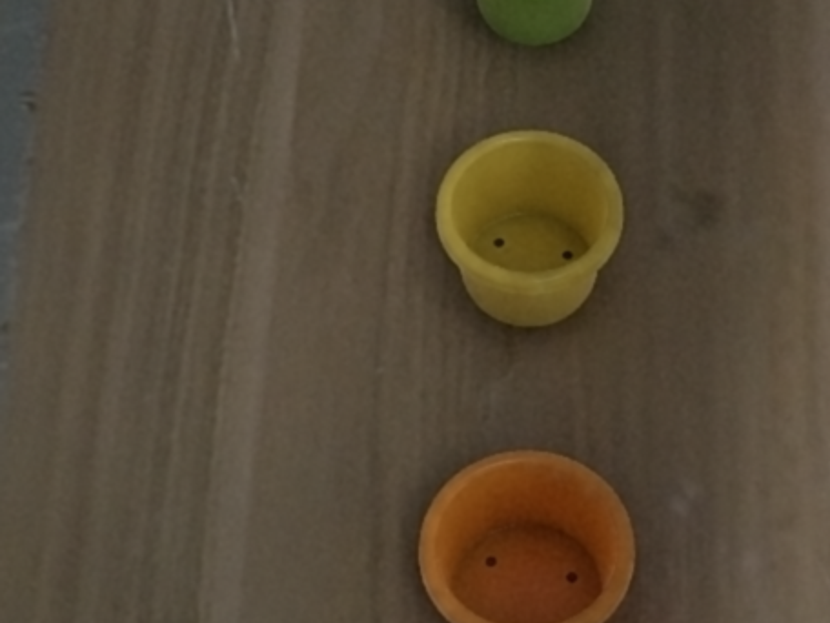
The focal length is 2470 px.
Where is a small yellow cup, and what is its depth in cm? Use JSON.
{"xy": [534, 248], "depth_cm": 71.9}
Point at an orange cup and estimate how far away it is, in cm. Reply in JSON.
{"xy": [541, 580], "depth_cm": 66.8}
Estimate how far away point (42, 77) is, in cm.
74.8
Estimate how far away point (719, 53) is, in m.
0.759
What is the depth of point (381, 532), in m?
0.678
